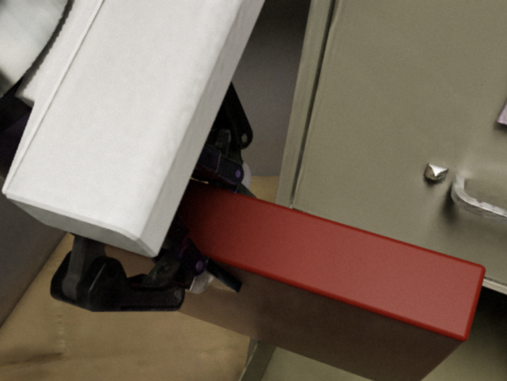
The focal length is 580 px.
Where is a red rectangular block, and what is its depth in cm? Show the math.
Position in the image: (307, 263)
Endpoints: (211, 259), (468, 336)
Size in pixels = √((468 - 211)² + (336 - 259)²) = 268 px
Real size ≈ 13.3 cm
Distance = focal length × real size / size in pixels = 580 × 13.3 / 268 = 28.8 cm
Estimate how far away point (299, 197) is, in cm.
54.1
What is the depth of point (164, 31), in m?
0.152
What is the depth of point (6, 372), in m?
0.873
